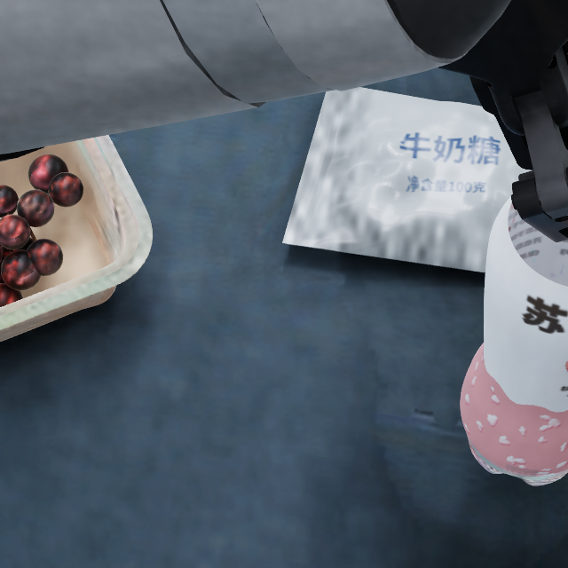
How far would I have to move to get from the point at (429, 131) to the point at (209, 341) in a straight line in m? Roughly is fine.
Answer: The 3D distance between the point at (429, 131) and the point at (209, 341) comes to 0.16 m.
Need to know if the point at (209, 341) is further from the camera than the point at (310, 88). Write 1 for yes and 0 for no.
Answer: 1
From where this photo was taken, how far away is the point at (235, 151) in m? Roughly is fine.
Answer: As far as I can tell, the point at (235, 151) is 0.93 m from the camera.
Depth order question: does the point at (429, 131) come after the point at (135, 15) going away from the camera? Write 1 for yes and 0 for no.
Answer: 1
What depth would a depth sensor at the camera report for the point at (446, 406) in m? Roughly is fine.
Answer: The point at (446, 406) has a depth from the camera of 0.84 m.
